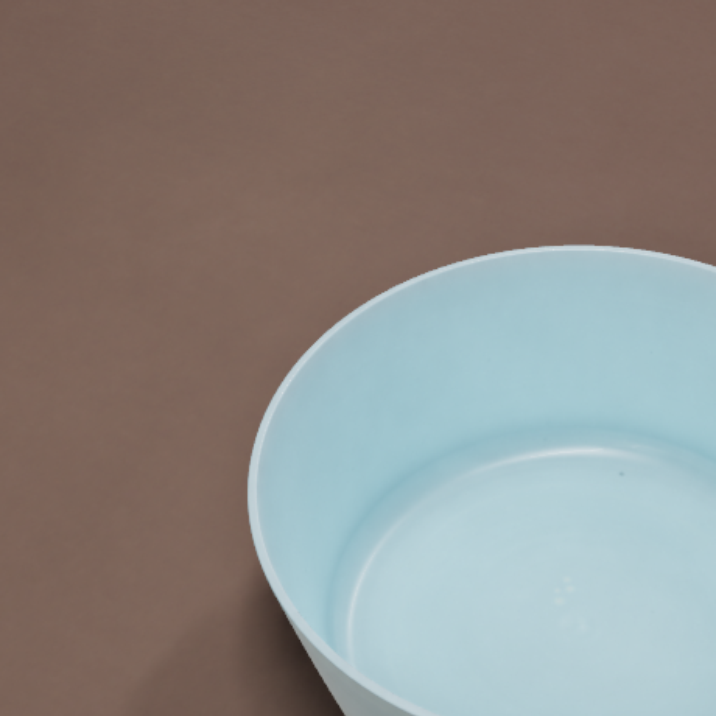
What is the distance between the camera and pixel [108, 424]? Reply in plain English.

Roughly 466 millimetres.

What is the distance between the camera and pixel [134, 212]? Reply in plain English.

Roughly 514 millimetres.

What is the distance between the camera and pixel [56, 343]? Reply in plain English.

Roughly 485 millimetres.

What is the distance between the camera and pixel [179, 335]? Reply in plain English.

Roughly 484 millimetres.

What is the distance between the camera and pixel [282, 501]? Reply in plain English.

Roughly 401 millimetres.

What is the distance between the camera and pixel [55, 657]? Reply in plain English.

Roughly 422 millimetres.

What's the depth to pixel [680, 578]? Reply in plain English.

Looks like 424 millimetres.

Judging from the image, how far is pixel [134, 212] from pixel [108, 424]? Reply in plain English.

The distance is about 68 millimetres.

